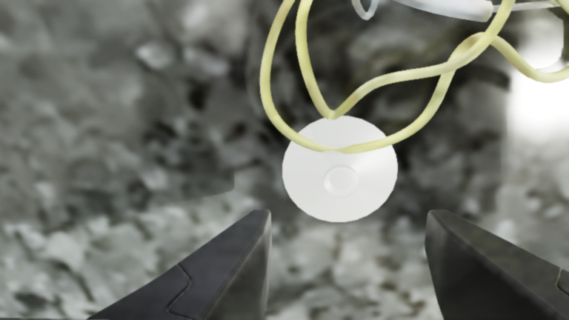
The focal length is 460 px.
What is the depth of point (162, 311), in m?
0.061
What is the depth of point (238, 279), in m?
0.076
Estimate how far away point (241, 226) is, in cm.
9.5
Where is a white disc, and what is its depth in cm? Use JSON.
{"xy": [337, 184], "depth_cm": 12.0}
